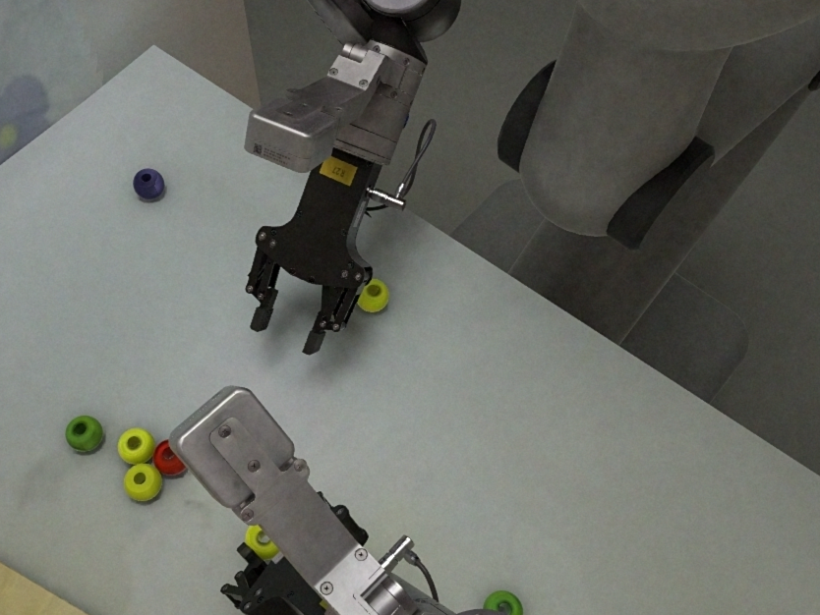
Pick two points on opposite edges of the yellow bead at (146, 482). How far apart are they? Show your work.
Actual span ≈ 2.8 cm
Endpoints: (124, 482), (161, 482)
Span in pixels = 161 - 124 = 37 px
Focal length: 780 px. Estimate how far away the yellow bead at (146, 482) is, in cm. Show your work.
Depth = focal length * actual span / span in pixels = 780 * 2.8 / 37 = 59.0 cm
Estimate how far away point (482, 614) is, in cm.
31.4
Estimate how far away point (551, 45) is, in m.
1.80
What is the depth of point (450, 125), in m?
1.71
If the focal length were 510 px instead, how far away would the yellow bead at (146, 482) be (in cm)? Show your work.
Depth = focal length * actual span / span in pixels = 510 * 2.8 / 37 = 38.6 cm
